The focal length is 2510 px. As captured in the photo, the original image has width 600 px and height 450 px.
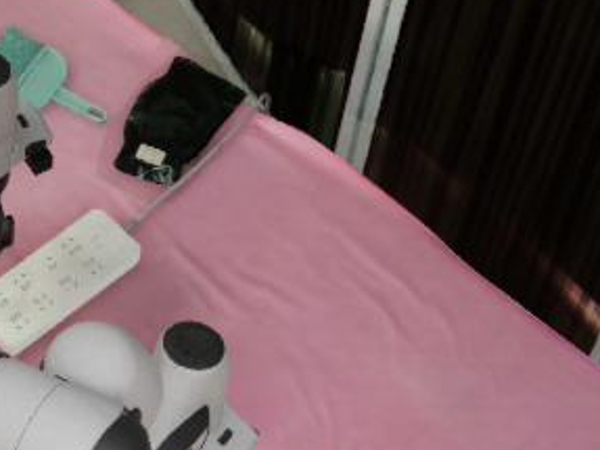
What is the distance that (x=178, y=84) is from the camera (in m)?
3.405

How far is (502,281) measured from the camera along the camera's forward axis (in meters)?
3.943

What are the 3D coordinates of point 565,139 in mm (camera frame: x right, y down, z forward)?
(377, -122, 3602)

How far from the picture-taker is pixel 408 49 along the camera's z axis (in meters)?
3.831

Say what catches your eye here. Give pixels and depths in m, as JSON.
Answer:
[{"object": "white power strip", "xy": [5, 308], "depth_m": 3.155}, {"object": "black package", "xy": [210, 91], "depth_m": 3.413}]

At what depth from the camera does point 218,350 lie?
8.904 feet

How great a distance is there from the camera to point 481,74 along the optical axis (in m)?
3.696

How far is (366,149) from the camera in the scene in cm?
407.5

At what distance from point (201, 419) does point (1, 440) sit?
0.453 meters

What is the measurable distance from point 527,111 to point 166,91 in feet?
1.872

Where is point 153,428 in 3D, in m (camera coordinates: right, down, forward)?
(-0.156, 0.217, 2.683)

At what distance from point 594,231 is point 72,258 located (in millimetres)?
845

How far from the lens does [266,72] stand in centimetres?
422.5

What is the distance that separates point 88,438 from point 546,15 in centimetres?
139.8

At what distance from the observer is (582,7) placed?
3.411 m
